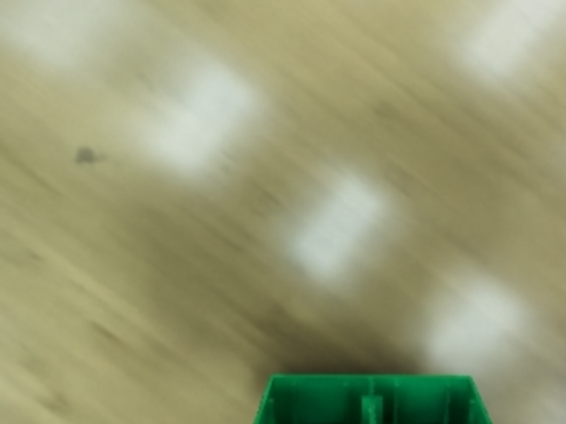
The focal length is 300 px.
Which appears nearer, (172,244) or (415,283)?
(415,283)

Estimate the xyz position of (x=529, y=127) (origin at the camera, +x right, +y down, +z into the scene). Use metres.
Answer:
(0.091, -0.031, 0.088)

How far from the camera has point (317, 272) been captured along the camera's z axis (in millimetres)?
116

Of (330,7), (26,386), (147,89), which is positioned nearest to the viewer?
(330,7)

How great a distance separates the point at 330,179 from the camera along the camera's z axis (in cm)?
11.0

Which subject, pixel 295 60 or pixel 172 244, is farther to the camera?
pixel 172 244

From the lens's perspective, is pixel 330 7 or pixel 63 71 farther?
pixel 63 71

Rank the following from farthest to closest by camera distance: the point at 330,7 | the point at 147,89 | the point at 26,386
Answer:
the point at 26,386, the point at 147,89, the point at 330,7

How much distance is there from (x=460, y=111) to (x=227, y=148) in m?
0.088

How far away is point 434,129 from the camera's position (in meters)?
0.098

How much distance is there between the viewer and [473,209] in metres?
0.097

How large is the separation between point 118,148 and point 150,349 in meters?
0.078

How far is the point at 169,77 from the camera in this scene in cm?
12.2

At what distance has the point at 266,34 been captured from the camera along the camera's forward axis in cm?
11.0

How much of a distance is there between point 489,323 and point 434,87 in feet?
0.304

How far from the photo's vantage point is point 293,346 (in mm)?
122

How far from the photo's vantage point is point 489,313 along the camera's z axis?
0.100 m

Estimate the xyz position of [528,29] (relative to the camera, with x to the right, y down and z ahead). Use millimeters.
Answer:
(89, -67, 84)

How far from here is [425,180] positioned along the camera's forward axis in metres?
0.101

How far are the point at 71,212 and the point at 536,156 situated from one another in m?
0.176

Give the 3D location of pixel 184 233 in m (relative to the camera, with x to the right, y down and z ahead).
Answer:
(-0.033, 0.007, 0.128)

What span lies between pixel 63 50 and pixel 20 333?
0.108 metres

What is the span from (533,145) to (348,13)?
0.084 meters
